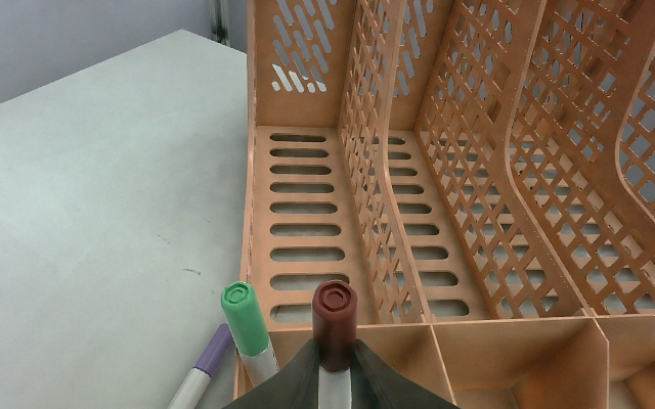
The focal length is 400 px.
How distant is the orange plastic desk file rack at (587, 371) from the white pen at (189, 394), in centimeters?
roughly 20.1 centimeters
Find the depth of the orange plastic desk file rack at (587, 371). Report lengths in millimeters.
roughly 189 millimeters
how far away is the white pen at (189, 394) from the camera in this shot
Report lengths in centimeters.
roughly 21.7 centimeters
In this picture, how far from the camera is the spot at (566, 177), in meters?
roughly 0.311 meters
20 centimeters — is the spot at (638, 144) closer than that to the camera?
no
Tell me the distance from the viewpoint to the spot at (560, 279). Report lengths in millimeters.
roughly 207 millimeters
